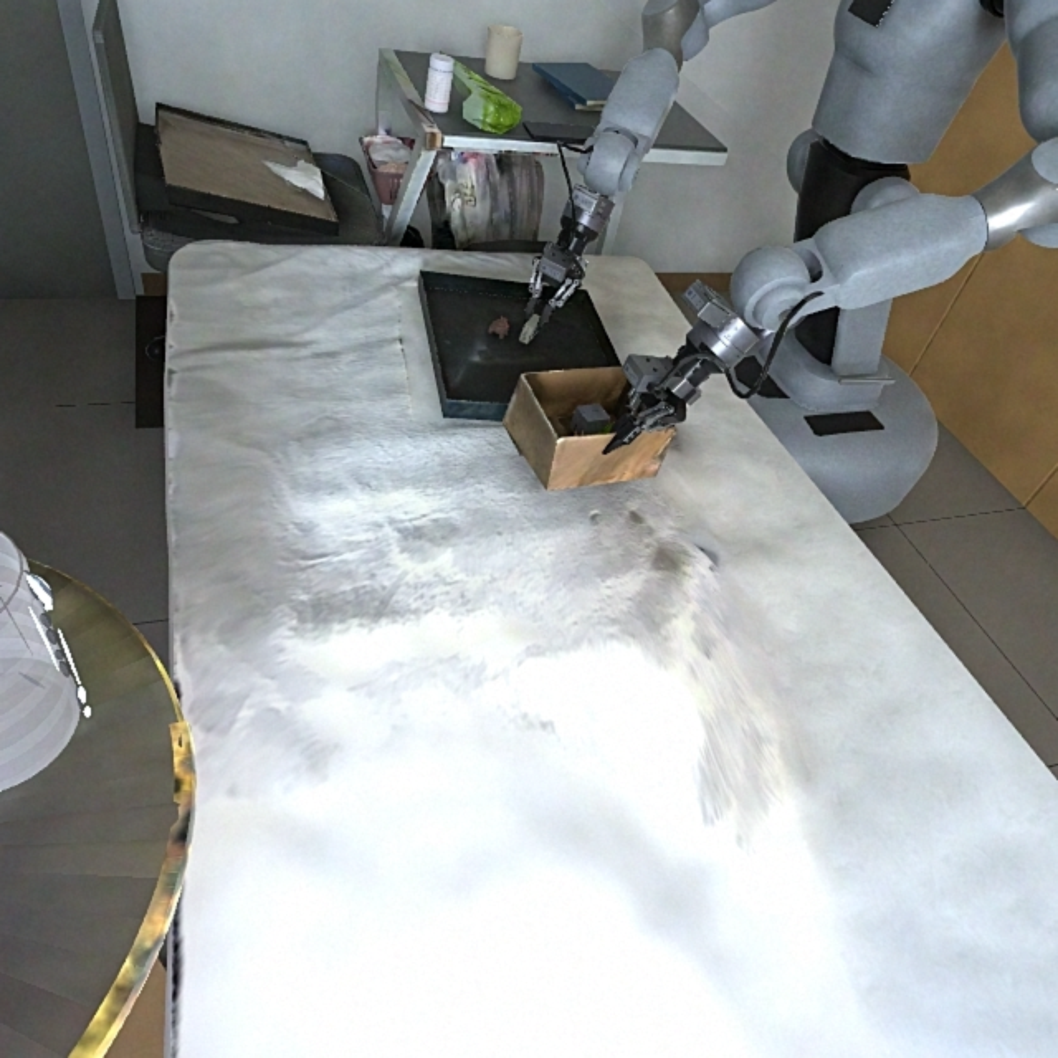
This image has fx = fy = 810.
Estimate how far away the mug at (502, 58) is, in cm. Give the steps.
Real size ≈ 11.7 cm
Opposite edges: (501, 79), (506, 26)
Size in pixels = √((506 − 501)² + (79 − 26)²) = 53 px
Distance from the camera = focal length × real size ÷ size in pixels = 810 × 11.7 ÷ 53 = 178.8 cm
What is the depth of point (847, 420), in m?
1.715
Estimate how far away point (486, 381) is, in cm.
136.9
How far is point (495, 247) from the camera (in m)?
2.003
